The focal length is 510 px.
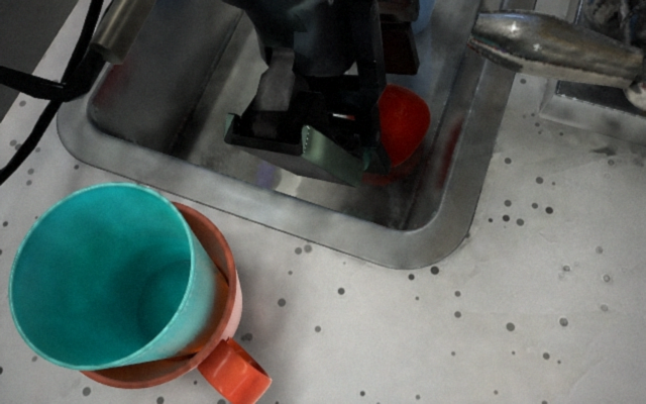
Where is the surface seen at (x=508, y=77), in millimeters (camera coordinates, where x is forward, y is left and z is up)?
(220, -80, 54)

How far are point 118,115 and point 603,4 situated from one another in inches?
8.43

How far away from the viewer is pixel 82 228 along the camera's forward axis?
15.0cm

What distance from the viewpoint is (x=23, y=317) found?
0.130 meters

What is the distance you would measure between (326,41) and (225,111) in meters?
0.142

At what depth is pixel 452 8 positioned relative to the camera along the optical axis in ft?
1.032

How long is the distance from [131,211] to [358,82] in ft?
0.327

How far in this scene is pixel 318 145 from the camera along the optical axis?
16.9cm

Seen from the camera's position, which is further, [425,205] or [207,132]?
[207,132]

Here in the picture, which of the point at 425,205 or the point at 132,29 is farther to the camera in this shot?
the point at 425,205

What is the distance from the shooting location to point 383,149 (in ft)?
0.785

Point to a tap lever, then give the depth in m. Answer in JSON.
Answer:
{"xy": [495, 31], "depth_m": 0.171}

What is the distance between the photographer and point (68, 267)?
15.2 cm

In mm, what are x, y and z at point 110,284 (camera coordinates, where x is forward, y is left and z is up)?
(174, 73, -28)

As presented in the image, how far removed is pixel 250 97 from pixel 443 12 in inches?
5.11

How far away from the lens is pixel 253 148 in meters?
0.170

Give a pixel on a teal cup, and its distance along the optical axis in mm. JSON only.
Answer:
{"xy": [105, 283], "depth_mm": 171}

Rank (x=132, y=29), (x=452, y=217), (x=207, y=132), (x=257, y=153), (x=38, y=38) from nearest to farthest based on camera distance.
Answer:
(x=132, y=29) < (x=257, y=153) < (x=452, y=217) < (x=207, y=132) < (x=38, y=38)

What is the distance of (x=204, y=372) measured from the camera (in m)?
0.152
